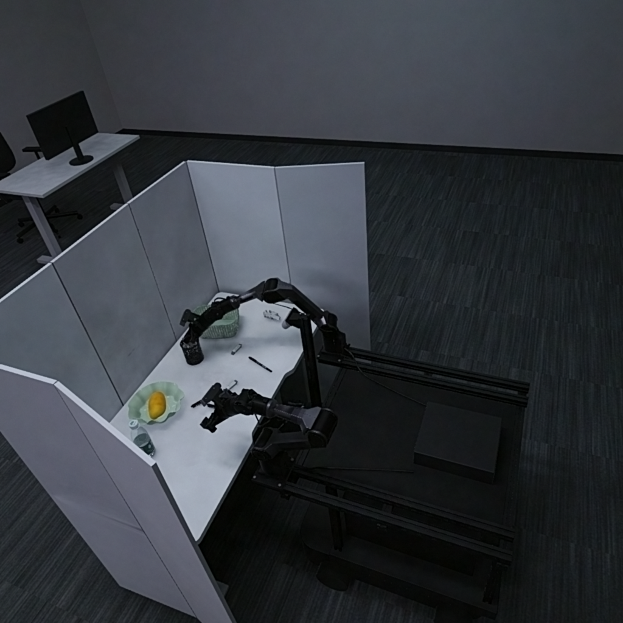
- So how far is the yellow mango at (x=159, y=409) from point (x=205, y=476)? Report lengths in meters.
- About 0.36m
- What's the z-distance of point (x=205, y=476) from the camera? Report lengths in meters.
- About 1.77m
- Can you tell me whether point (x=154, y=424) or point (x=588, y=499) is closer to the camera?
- Point (x=154, y=424)
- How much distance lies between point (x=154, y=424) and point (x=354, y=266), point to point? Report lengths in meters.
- About 1.08m
